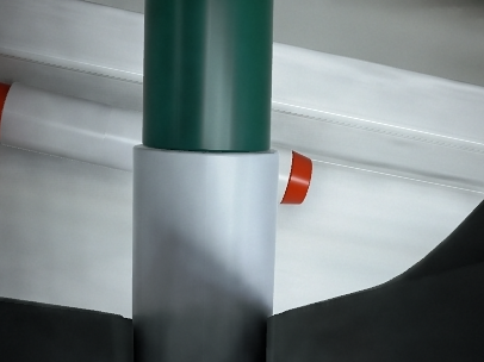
Prompt: Could you work out how far sideways the hand must move to line up with the marker at pixel (x=42, y=132)?
A: right: 5.0 centimeters
B: left: 5.0 centimeters
Response: B: left: 5.0 centimeters

Prompt: In gripper-forward terms, how far away is the marker at pixel (x=42, y=132) from the tips?
A: 36.2 centimeters
B: 6.6 centimeters
C: 20.5 centimeters
D: 11.6 centimeters
Response: D: 11.6 centimeters

